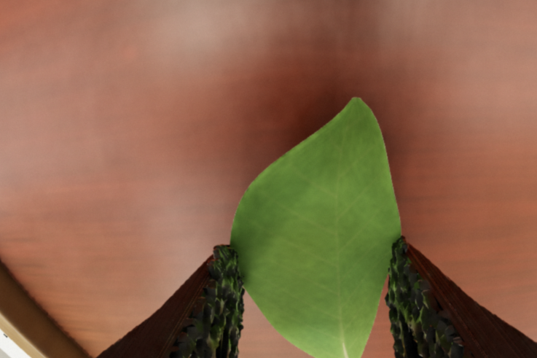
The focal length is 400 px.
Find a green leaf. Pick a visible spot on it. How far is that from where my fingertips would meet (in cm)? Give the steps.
Where the fingertips would meet: at (313, 260), depth ≈ 10.2 cm
Green leaf: at (321, 238), depth ≈ 9.6 cm
Forward = object depth - fingertip depth = 9.6 - 10.2 = -0.6 cm
Right of the fingertips ≈ 0.2 cm
Down from the fingertips ≈ -0.6 cm
Total distance = √(forward² + right² + down²) = √((-0.6)² + 0.2² + (-0.6)²) = 0.9 cm
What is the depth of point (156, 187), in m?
0.134
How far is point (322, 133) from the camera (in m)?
0.074
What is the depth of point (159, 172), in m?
0.130
